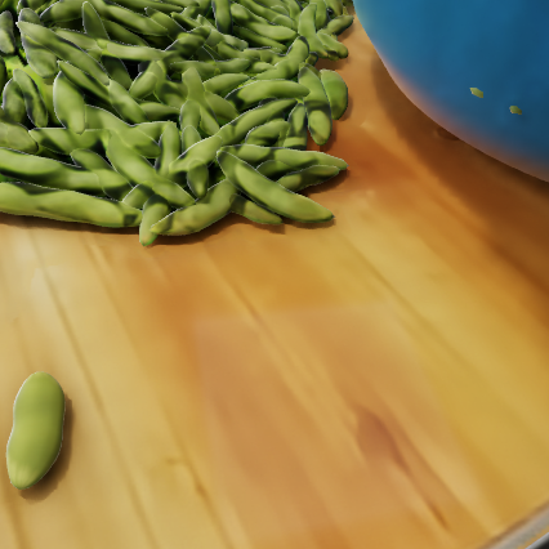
Give me a length estimate for the green edamame pod at pixel (41, 405). Use centimetres. Number only.
3

Planning a pinch grasp: is the green edamame pod at pixel (41, 405) narrower than the 2.4 centimeters finger gap? Yes or no?
Yes

How far into the scene is the green edamame pod at pixel (41, 405), counting from the camera, in centimetres? Number only.
16

Where along the depth axis is the pod at pixel (39, 114), counting from the camera, in centimetres? Number only.
25

